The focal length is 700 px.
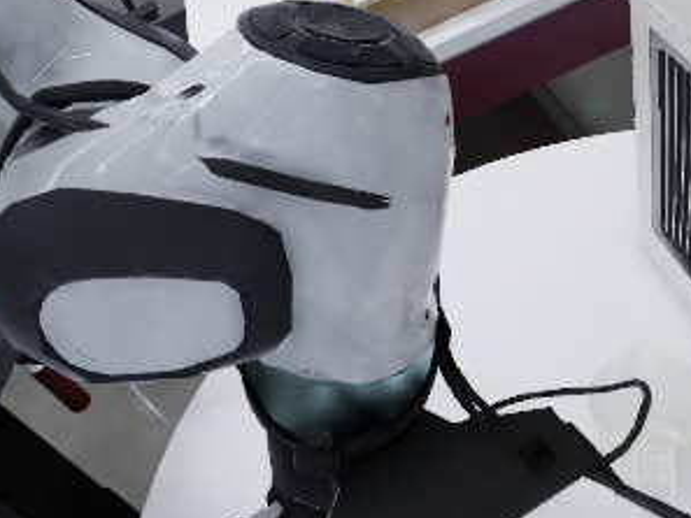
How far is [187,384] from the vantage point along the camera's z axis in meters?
1.845

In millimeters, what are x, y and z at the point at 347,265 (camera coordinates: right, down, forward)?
(0, 3, 247)

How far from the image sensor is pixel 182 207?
8.94 inches

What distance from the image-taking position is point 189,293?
0.230 meters

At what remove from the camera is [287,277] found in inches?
9.68

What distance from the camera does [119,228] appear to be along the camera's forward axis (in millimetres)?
221

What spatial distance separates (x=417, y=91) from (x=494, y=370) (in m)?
0.481

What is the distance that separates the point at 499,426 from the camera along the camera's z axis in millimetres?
321

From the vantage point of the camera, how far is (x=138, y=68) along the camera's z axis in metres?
0.295

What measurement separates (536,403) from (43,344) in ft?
1.602

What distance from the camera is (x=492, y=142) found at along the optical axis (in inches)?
83.65

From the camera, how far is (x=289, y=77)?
21.7cm

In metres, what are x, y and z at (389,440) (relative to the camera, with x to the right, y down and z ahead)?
(0.019, 0.082, 0.309)

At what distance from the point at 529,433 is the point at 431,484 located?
0.182 feet

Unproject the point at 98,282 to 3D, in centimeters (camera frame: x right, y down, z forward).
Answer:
(-7.9, 0.8, 22.2)

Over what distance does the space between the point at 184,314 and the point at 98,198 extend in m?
0.047

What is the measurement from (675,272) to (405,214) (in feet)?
1.573
